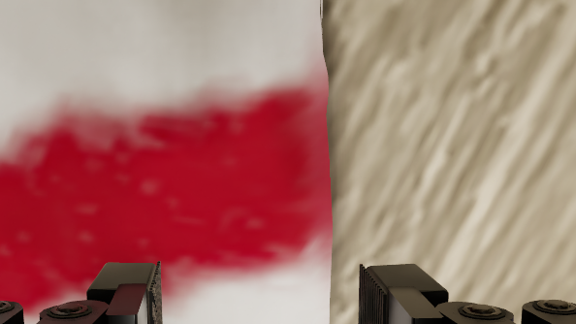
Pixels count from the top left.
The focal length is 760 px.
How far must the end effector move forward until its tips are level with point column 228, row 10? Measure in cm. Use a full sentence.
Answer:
Along the tool axis, point column 228, row 10 sits beyond the tool tip by 3.0 centimetres.
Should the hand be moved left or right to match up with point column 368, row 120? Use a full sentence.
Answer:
To bring the tool in line with point column 368, row 120, nudge it right.
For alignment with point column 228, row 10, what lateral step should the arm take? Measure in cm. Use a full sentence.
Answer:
Centering the tool tip on point column 228, row 10 calls for a sideways translation of 0.5 centimetres left.
